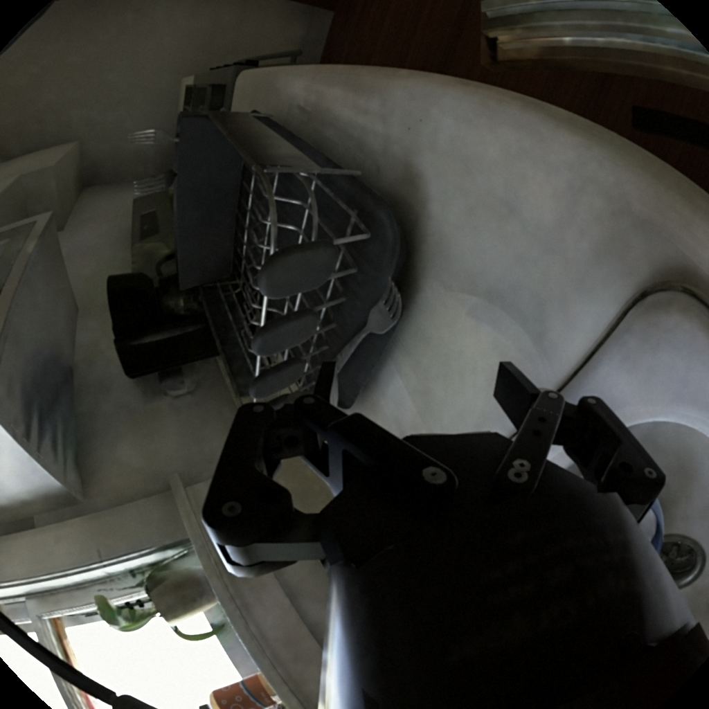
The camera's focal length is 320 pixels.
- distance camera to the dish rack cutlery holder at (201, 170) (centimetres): 37.1
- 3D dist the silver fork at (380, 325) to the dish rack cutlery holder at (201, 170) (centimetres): 35.1
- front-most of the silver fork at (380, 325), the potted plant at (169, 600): silver fork
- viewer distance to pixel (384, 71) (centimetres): 22.4
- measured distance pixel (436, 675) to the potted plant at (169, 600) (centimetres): 55.0
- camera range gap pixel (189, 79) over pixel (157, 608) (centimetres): 68.1
